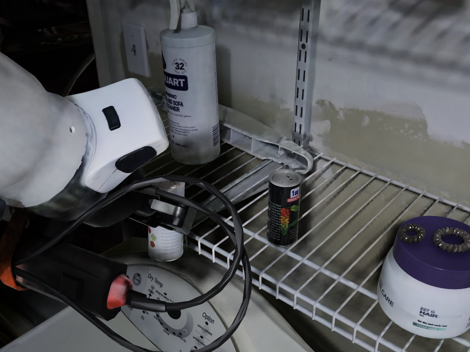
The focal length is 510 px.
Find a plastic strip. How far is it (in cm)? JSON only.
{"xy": [235, 123], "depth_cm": 86.8}
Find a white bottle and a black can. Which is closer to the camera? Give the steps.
White bottle: pixel (181, 65), depth ≈ 72.4 cm
Black can: pixel (289, 193), depth ≈ 59.4 cm
Compare the depths: 59.4 < 72.4
Closer to the camera: black can
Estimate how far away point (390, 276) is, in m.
0.51
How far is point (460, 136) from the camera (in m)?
0.71
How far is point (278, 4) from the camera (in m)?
0.81
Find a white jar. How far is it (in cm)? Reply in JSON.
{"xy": [426, 306], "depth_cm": 48.6}
